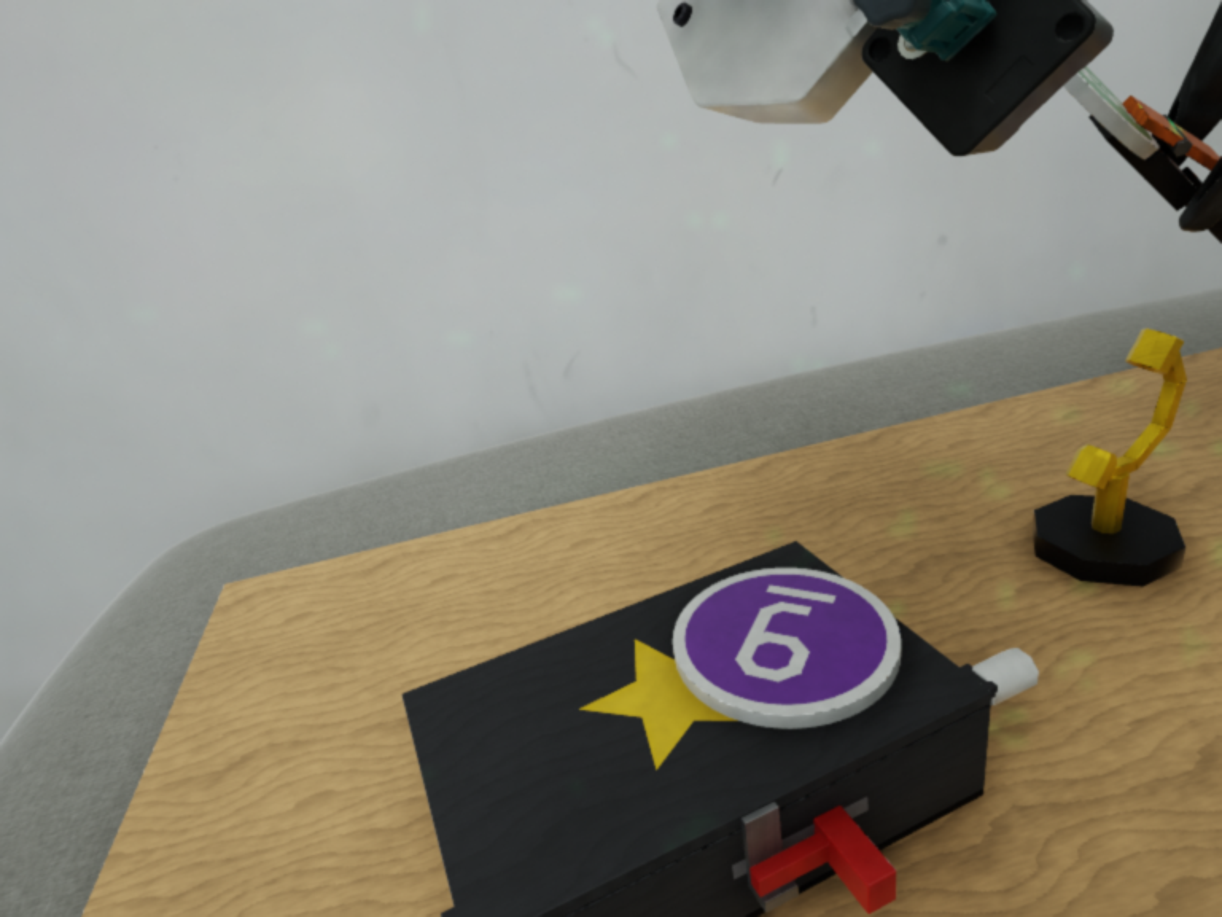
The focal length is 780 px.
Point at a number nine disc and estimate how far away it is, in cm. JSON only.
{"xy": [842, 634], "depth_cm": 21.5}
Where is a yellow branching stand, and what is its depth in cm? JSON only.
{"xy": [1141, 538], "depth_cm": 28.2}
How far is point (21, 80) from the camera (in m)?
0.509
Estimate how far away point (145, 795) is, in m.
0.259
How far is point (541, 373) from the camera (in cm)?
66.2
